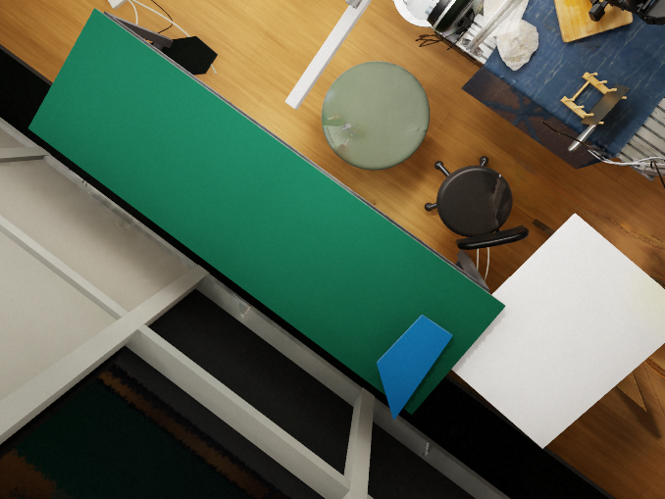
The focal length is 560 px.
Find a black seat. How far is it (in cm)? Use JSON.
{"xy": [472, 189], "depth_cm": 250.6}
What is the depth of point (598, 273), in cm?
221.3
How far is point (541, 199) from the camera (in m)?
2.884
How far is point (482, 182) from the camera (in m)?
2.495
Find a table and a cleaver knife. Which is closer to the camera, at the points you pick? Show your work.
Table: pixel (524, 359), depth ~ 231.8 cm
Cleaver knife: pixel (599, 113), depth ~ 204.6 cm
Depths: 204.6 < 231.8
Answer: cleaver knife
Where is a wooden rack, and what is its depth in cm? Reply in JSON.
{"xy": [576, 109], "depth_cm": 210.1}
